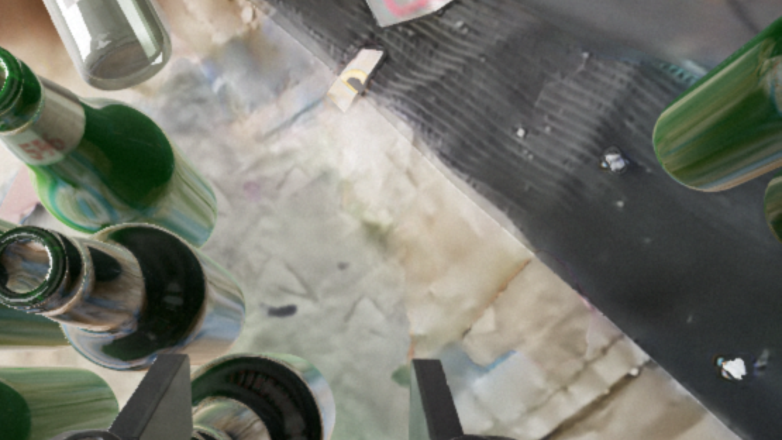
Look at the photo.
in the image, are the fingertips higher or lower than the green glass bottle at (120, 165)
Lower
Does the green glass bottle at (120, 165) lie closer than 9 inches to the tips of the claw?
Yes
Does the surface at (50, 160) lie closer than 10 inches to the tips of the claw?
Yes
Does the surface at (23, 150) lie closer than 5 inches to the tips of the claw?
No
